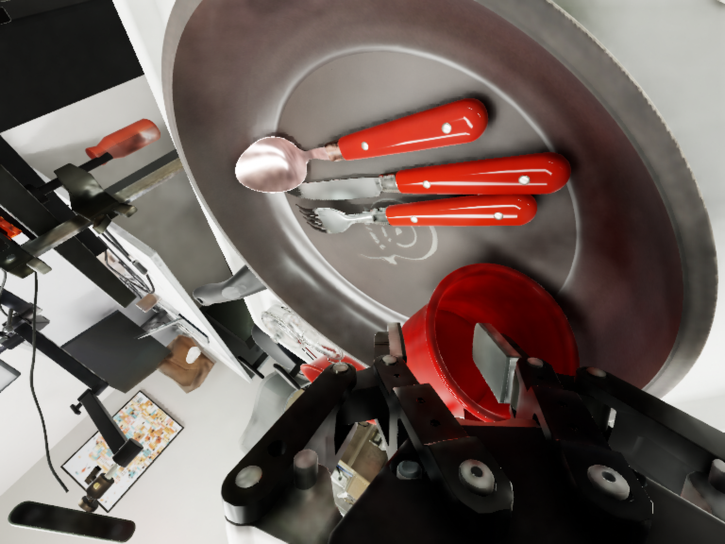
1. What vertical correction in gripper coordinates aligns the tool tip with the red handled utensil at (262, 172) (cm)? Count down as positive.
-9.1
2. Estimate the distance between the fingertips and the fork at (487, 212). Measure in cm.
7.2
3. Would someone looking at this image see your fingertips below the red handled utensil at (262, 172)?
yes
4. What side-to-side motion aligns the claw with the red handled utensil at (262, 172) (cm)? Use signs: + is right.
-12.2
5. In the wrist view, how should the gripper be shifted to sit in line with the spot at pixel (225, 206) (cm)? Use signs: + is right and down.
-16.2, -6.4
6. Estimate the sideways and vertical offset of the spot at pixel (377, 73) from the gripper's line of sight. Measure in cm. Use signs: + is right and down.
-3.2, -13.3
